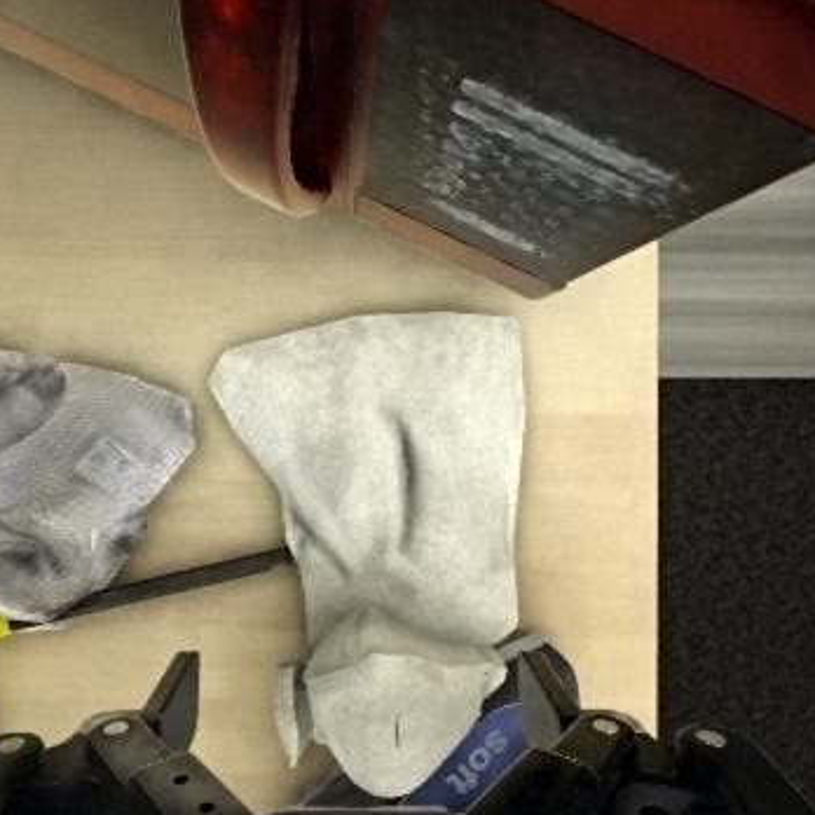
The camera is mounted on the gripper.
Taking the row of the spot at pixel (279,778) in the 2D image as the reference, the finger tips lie above it.
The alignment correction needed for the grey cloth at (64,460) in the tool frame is 15.1 cm left and 4.0 cm up.
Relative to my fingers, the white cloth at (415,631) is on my right.
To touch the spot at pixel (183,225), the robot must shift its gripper 10.2 cm left, 17.2 cm up and 19.2 cm forward.
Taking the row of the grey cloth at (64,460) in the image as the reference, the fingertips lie below it.
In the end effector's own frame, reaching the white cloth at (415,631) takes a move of 3.1 cm right, 5.1 cm down and 15.5 cm forward.
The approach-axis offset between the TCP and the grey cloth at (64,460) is 14.6 cm.
